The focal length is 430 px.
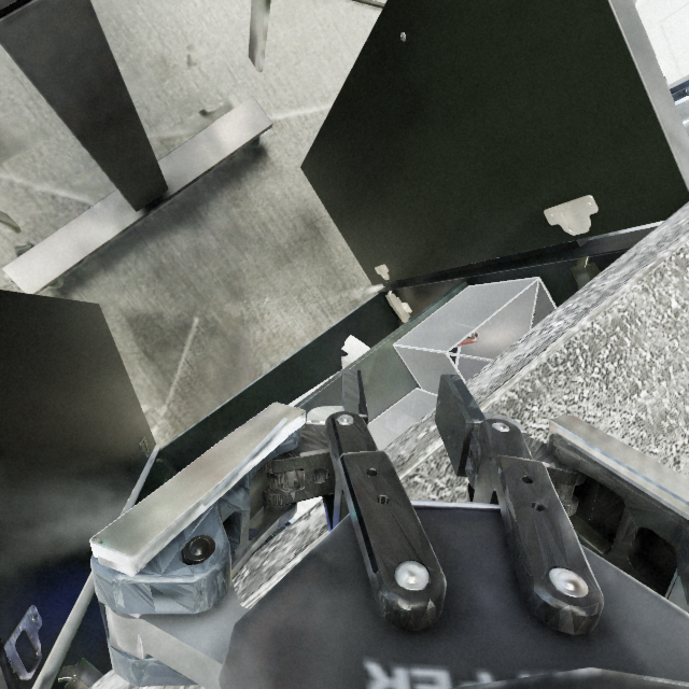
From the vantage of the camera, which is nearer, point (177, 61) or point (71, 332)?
point (71, 332)

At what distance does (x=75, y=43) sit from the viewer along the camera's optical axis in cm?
39.0

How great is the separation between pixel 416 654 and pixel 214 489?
0.154 ft

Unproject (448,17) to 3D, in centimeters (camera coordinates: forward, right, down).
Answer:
(40.4, 9.7, -30.4)

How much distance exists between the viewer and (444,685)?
6.1 cm

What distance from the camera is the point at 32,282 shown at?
2.752ft

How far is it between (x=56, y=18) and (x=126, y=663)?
1.535 feet

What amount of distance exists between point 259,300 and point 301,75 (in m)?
0.55

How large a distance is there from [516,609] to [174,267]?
40.56 inches

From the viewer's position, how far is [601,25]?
0.30 meters

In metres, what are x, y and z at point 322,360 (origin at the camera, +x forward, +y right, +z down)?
(0.962, -0.049, 0.035)

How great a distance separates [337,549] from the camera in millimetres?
82

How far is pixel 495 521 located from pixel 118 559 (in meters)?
0.07

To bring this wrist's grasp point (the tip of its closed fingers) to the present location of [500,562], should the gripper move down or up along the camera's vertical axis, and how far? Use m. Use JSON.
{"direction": "down", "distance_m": 0.021}

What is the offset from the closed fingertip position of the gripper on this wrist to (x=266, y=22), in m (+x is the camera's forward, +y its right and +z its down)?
(0.183, -0.085, -0.283)

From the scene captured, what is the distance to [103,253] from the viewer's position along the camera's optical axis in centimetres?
94.8

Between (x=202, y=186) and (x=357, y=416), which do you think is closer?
(x=357, y=416)

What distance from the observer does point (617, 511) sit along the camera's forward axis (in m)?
0.11

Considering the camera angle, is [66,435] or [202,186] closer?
[66,435]

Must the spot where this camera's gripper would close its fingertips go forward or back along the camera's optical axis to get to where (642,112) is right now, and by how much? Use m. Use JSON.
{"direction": "forward", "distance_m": 0.142}

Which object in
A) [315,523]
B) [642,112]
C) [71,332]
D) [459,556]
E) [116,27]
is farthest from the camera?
[116,27]

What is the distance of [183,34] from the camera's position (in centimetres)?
96.8

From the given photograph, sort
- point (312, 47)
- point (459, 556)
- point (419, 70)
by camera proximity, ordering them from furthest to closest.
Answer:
point (312, 47)
point (419, 70)
point (459, 556)

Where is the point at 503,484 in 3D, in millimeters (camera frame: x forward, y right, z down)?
(95, 35, 31)

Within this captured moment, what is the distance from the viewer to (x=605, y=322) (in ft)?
0.83

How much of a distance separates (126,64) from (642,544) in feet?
3.92

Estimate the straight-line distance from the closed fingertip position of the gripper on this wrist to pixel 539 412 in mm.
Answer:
117
